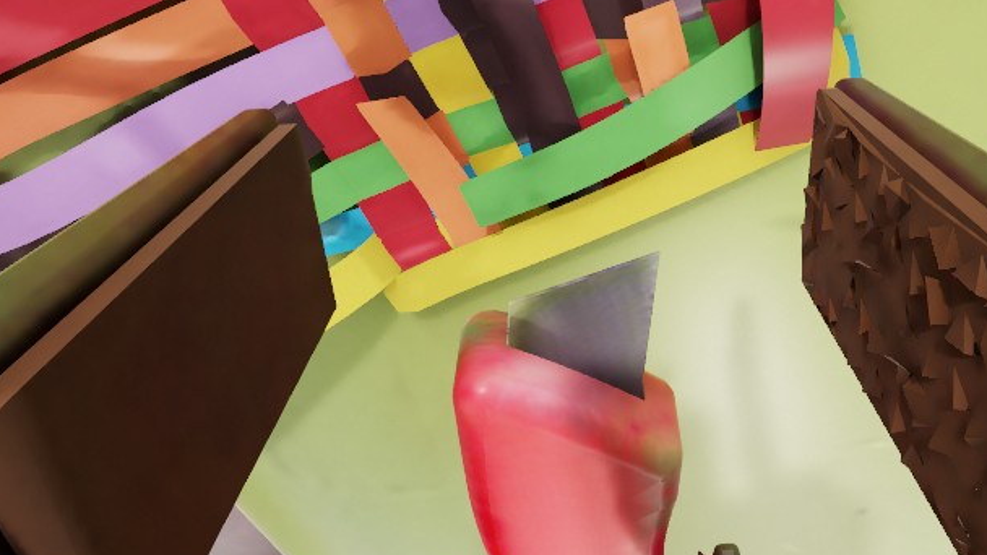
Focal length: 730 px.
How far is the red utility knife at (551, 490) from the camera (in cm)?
10.0
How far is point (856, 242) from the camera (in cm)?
7.3
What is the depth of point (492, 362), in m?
0.090
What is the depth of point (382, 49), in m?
0.164
